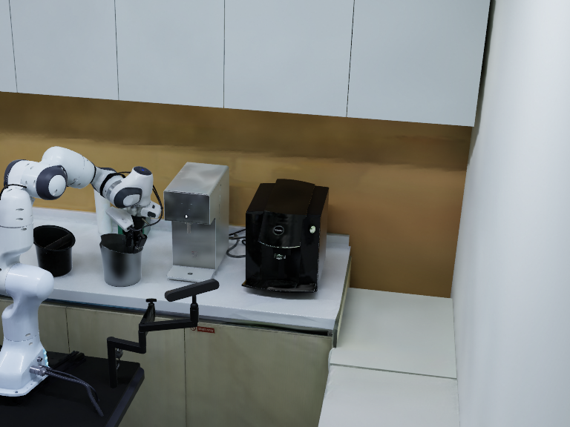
> Give me the depth of the silver water dispenser near (201, 242). Give it in cm.
325
> Estimate the camera's range to the black coffee machine near (272, 236). Give it in cm.
307
> Say how far the silver water dispenser near (201, 242) is from the surface at (416, 88). Give it in cm.
103
> is the surface at (276, 131) behind the surface at (517, 296) depth-wise
(Y/N)
Y
> Along the viewing direction, how far away is the surface at (17, 296)? Give it in cm.
257
> For this image, determine the depth of the surface at (416, 88). Give it in cm.
294
> For this image, determine the depth of the surface at (49, 388). Give it in cm.
272
> Need the farther of the surface at (121, 398) and the surface at (424, 137) from the camera.
surface at (424, 137)
